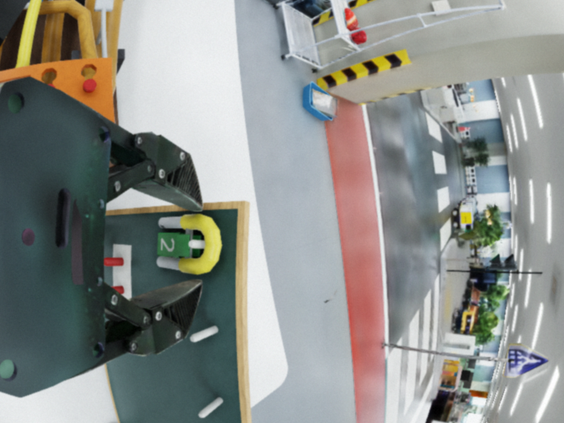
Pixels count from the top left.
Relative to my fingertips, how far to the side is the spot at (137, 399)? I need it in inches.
left: 4.5
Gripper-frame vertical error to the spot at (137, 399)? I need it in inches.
down: 7.1
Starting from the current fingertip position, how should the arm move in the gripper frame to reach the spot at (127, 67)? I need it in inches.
left: 7.0, up: 9.9, forward: 1.9
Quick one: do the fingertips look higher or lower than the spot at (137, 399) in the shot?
higher
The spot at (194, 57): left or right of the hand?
left
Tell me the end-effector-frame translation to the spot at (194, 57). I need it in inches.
left: 4.5, up: 12.3, forward: 5.2
